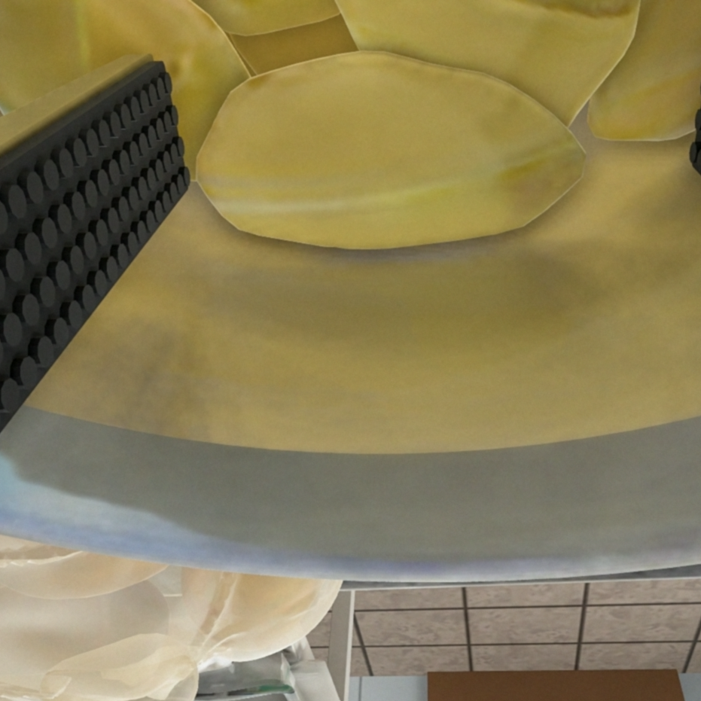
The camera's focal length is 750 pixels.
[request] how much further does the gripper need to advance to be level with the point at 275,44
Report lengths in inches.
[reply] 1.2 inches
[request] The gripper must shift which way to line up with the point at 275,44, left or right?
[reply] left
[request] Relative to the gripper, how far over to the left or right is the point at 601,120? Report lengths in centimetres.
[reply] right by 3.1 centimetres
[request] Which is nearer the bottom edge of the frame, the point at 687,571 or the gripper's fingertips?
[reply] the point at 687,571
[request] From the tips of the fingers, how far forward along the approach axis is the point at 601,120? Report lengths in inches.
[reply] 0.5 inches
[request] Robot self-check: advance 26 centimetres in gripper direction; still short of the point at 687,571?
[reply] no
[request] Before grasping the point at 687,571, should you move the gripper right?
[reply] yes
